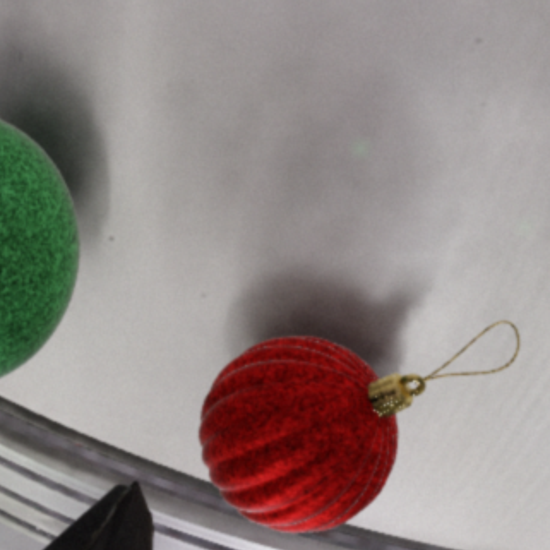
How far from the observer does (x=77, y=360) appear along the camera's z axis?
0.209 metres

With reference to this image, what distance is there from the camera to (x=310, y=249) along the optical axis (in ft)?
0.521

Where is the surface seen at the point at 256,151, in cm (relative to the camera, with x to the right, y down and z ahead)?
(-0.6, -3.3, 14.8)

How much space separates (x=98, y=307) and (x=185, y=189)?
0.061 m

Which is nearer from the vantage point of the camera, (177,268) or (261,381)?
(261,381)

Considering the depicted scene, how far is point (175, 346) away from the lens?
191 millimetres

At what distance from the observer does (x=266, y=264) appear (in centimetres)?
16.5

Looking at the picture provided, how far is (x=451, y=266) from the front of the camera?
0.150 metres

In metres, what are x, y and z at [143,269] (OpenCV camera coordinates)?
(-0.043, -0.002, 0.178)

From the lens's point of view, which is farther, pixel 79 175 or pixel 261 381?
pixel 79 175

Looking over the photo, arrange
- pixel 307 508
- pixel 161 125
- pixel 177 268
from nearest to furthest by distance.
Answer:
pixel 307 508, pixel 161 125, pixel 177 268

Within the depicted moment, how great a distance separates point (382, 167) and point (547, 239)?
5.0 centimetres

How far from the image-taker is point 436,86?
0.127m

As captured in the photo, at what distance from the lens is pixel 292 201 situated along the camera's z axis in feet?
0.502

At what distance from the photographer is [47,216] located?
133mm

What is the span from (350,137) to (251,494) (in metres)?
0.096

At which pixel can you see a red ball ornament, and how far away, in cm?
(316,465), 12.9 cm
